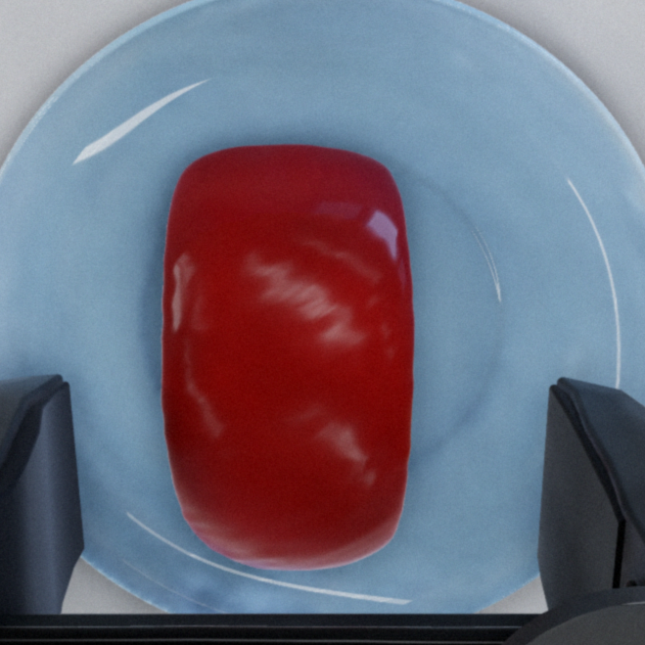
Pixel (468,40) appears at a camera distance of 0.15 metres.
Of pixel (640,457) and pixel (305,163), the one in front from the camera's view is pixel (640,457).
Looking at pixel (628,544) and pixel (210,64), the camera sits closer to pixel (628,544).
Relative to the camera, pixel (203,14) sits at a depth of 0.14 metres.
